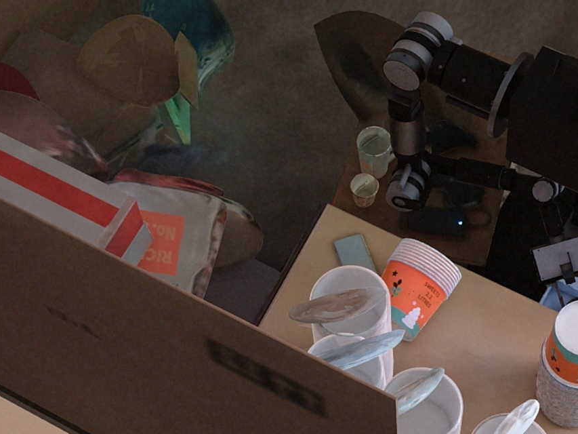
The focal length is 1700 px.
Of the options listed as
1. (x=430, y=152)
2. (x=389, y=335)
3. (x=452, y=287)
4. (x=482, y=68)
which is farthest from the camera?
(x=430, y=152)

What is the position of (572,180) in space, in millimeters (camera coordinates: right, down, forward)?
(635, -81, 3810)

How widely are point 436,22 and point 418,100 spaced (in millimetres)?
186

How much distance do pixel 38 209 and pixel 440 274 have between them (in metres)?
0.962

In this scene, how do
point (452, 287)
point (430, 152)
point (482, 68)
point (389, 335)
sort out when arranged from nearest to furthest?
point (389, 335), point (482, 68), point (452, 287), point (430, 152)

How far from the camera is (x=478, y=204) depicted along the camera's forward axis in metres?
4.412

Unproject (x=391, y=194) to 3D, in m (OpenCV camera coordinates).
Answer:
(0.250, -0.053, 4.124)

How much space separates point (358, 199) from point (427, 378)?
990 mm

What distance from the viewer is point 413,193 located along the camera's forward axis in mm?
4113

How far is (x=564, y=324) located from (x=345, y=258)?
699mm

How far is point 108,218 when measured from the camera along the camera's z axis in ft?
13.176

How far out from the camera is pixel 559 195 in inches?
180.39

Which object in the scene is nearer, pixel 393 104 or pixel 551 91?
pixel 551 91

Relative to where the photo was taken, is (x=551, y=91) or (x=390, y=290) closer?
(x=551, y=91)

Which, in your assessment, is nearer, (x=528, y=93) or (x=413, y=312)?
(x=528, y=93)

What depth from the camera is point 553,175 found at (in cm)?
383.4

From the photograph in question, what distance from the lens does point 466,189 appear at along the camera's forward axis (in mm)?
4418

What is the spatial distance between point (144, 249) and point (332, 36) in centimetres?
79.7

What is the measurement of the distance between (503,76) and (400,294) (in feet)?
1.863

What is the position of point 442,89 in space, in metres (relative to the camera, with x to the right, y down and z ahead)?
(0.346, -0.287, 3.837)

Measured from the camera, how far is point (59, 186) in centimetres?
406.9

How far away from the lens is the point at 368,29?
4583 millimetres

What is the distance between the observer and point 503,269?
4496 mm
